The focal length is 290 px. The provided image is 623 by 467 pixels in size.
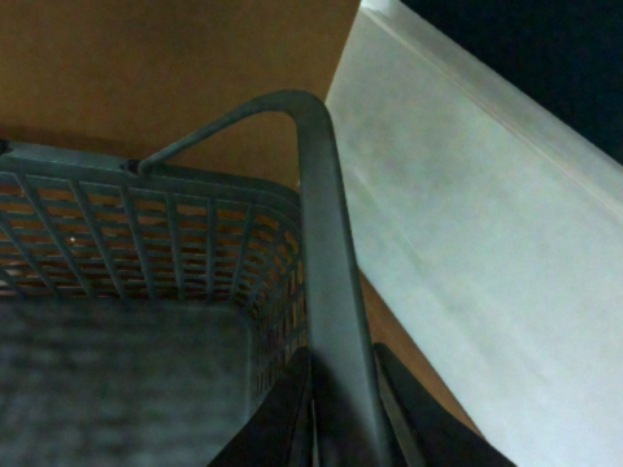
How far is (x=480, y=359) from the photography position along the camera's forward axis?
1.392 ft

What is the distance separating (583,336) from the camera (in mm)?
306

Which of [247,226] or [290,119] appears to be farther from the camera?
[290,119]

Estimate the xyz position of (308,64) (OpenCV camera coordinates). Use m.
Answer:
(-0.003, -0.255, 0.437)

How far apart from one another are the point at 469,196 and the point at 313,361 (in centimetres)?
34.5

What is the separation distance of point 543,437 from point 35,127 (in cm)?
72.2

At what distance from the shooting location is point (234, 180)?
0.895 feet

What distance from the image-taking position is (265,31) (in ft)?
1.194

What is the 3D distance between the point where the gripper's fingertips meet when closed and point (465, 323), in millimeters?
409

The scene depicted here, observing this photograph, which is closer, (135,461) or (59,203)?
(59,203)

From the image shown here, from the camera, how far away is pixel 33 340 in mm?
365

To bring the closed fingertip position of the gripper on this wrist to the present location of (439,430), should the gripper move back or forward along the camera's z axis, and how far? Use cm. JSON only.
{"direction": "back", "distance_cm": 4.3}

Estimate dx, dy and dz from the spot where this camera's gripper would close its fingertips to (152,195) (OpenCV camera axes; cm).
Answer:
(-15.3, -7.8, 17.1)

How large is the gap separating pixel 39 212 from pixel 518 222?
48.4 cm

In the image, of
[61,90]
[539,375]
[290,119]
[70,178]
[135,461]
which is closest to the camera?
[70,178]

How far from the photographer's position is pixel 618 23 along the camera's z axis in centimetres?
24.3

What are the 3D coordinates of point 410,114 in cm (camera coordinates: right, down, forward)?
(13.7, -16.3, 39.2)

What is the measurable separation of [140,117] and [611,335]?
22.85 inches

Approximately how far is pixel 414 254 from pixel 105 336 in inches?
17.78

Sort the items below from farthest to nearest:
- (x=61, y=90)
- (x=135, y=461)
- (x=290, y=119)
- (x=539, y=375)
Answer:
(x=290, y=119), (x=539, y=375), (x=135, y=461), (x=61, y=90)

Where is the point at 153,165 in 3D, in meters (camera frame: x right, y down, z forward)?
(-0.130, -0.057, 0.247)

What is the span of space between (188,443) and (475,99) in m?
0.517

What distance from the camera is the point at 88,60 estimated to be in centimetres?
29.5

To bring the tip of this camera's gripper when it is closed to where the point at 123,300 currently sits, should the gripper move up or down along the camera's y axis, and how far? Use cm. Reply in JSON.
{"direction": "down", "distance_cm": 4.8}

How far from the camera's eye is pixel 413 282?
1.593 feet

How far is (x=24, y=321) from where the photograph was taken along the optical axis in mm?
374

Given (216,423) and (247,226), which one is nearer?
(247,226)
